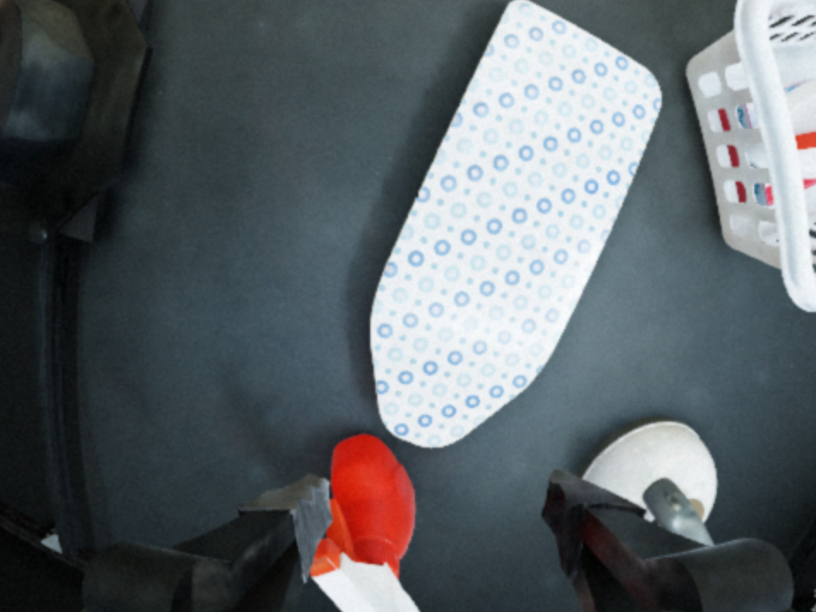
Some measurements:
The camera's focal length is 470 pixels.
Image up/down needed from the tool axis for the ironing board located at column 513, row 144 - up
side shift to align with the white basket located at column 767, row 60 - right 6.7 in
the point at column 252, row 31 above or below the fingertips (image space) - above
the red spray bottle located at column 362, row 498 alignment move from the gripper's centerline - left 1.8 in / down 3.4 in
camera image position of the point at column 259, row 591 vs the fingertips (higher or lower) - lower
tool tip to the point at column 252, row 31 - 11.3 in
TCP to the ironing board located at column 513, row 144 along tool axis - 5.5 in
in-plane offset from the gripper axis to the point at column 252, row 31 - left 4.8 in / up 8.3 in
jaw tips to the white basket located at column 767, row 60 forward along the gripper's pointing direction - 2.7 in
